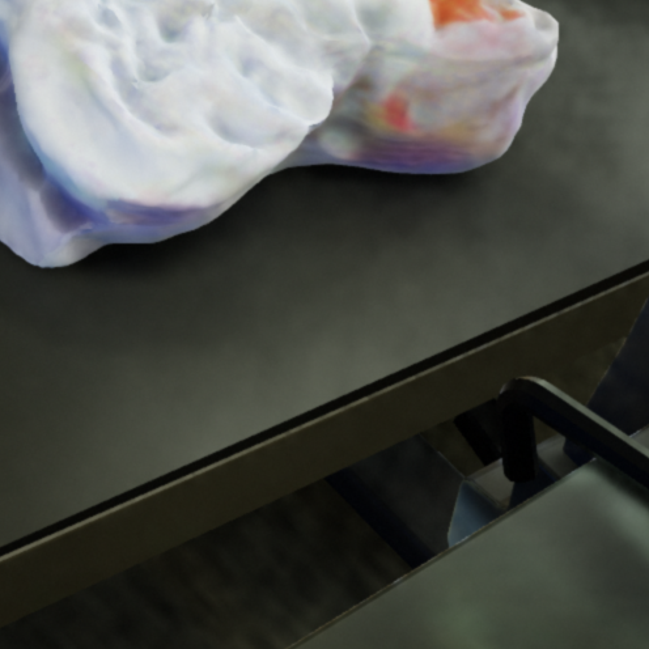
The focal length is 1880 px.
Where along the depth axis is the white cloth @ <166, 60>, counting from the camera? Roughly 55.0 cm.
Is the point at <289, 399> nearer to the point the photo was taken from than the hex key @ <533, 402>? no
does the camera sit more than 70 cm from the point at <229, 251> no
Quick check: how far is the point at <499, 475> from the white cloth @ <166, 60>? Estimated: 21.1 cm.
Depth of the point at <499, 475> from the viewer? 38.8 cm, roughly.
